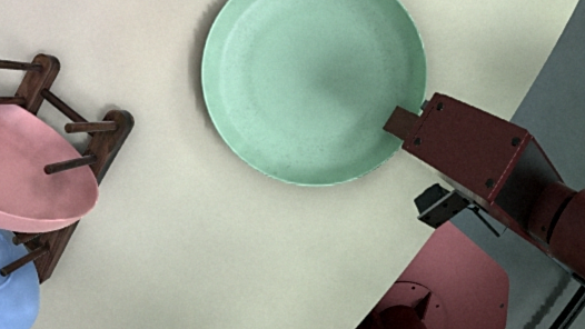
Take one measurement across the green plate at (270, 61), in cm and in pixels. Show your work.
Actual size: about 19.6 cm
Edges: (201, 73), (427, 73)
Size in pixels = 427 - 201 = 226 px
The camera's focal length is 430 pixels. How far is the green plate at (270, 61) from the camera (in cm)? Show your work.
Distance from the camera = focal length * actual size / size in pixels = 430 * 19.6 / 226 = 37.3 cm
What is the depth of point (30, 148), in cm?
36.3
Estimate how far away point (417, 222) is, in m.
0.39
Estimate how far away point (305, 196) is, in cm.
39.2
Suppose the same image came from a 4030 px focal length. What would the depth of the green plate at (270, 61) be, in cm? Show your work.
Distance from the camera = focal length * actual size / size in pixels = 4030 * 19.6 / 226 = 349.5 cm
